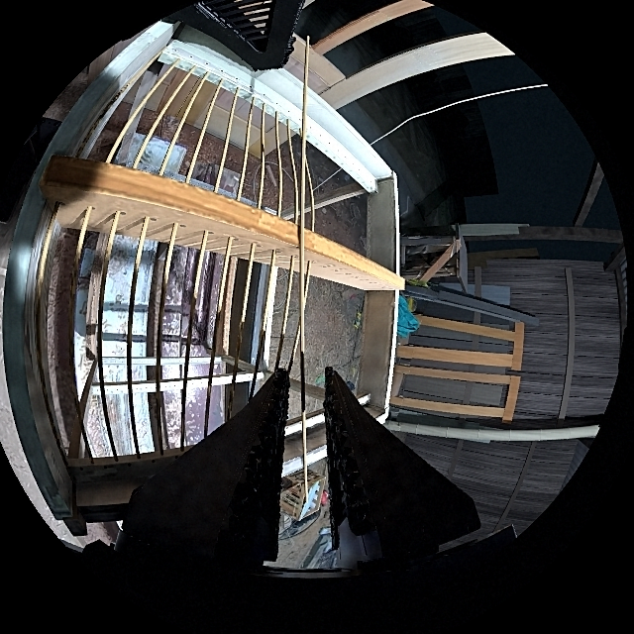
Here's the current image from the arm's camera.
Could you estimate how far the point at (294, 180) is from the camera?
9.9 cm
Check whether the point at (284, 199) lies at a greater depth than the thin wooden rod seen at (303, 154).
yes
How far is the point at (325, 59) from me, looking through this camera?
47.9 cm
